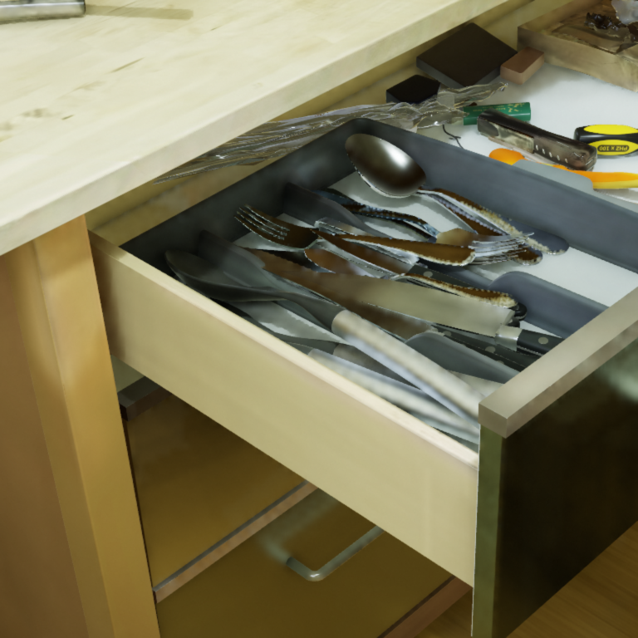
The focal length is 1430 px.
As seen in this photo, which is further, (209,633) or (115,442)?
(209,633)

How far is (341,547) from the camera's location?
1458 millimetres

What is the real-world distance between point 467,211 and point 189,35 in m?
0.290

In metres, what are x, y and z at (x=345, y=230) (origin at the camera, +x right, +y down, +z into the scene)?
(0.022, -0.074, 1.207)

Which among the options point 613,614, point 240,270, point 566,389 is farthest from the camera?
point 613,614

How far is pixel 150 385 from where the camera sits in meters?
1.154

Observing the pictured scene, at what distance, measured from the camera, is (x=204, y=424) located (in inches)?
47.97

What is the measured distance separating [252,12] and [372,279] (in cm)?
24.0

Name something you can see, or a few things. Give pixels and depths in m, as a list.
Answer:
- kitchen utensil [184,261]: 1.185 m
- dark rectangular block [486,56]: 1.483 m
- large knife [465,308]: 1.108 m

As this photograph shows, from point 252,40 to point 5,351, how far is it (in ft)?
1.034

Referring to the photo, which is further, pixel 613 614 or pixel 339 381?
pixel 613 614

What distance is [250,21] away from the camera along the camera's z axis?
1153 millimetres

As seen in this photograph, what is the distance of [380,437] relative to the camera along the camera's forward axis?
0.910 metres

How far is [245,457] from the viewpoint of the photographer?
127.8 centimetres

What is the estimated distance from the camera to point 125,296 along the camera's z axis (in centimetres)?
106.5

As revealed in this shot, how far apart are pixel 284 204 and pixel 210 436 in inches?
8.42

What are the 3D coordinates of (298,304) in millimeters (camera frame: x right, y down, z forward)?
(-15, -11, 1085)

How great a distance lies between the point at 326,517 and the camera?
4.641 ft
